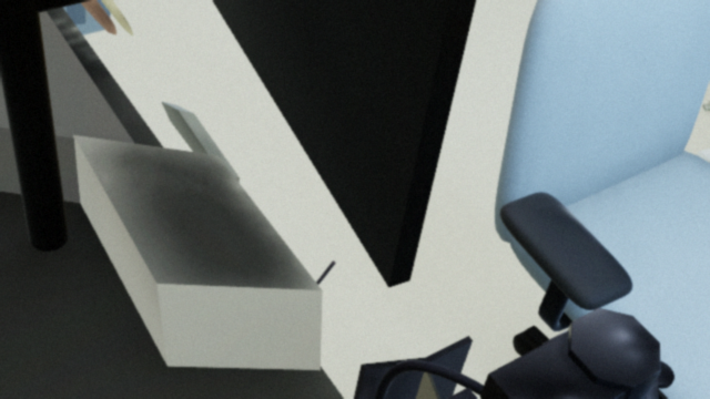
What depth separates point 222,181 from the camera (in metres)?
0.947

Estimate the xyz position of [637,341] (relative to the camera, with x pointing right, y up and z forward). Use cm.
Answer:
(34.8, -17.6, 115.9)

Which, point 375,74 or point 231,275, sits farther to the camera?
point 231,275

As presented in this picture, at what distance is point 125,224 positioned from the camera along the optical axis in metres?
0.891

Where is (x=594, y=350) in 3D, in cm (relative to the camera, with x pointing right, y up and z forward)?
(29.0, -18.4, 114.1)

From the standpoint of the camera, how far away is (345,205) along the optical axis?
3.003 ft

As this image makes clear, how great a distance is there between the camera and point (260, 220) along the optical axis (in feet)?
3.006

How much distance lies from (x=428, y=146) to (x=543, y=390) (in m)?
0.467

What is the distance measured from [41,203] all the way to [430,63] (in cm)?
45.0

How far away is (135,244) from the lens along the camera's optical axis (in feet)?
2.872

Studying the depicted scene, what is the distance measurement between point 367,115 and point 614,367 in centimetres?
50.8

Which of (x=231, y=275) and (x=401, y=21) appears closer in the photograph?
(x=401, y=21)

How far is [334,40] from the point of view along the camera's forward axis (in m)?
0.846

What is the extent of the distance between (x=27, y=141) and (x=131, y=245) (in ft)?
0.449

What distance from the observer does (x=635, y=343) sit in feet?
3.797

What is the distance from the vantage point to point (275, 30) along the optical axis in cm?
96.9

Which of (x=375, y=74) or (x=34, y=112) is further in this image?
(x=34, y=112)
